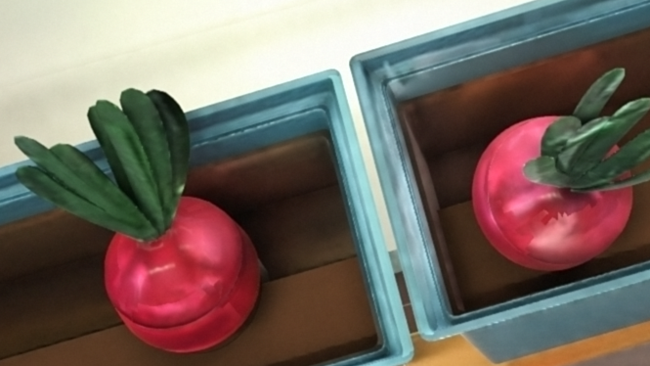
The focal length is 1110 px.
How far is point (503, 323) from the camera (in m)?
0.363
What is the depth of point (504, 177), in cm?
34.5
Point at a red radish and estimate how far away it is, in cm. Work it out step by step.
Position in the image: (572, 201)
Opposite edges: (529, 119), (620, 231)
Size in pixels = √((620 - 529)² + (231 - 119)²) = 144 px
Actual size ≈ 4.5 cm
Distance = focal length × actual size / size in pixels = 1110 × 4.5 / 144 = 34.7 cm
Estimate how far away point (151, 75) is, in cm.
123.3
